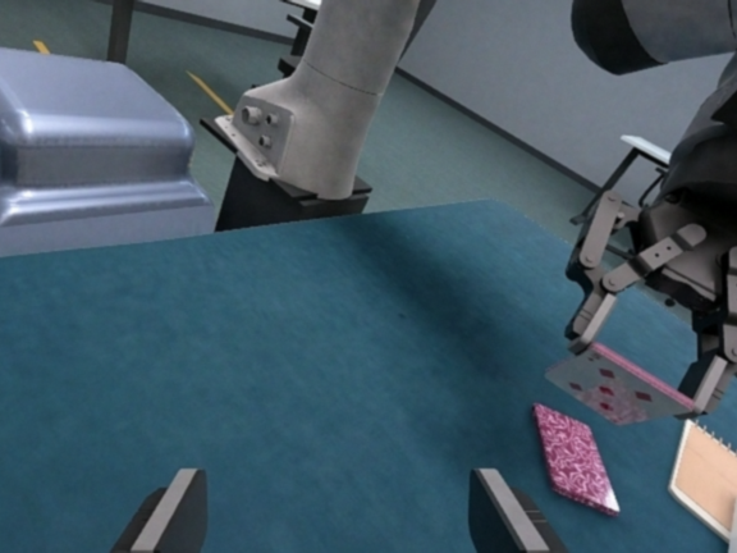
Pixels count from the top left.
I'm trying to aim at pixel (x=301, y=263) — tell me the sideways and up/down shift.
0.034 m left / 0.038 m up

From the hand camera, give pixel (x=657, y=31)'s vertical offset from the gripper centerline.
0.212 m up

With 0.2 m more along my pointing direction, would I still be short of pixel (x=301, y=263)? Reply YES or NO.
YES

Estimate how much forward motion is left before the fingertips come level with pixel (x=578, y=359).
0.143 m

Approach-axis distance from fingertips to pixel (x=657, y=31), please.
0.211 m

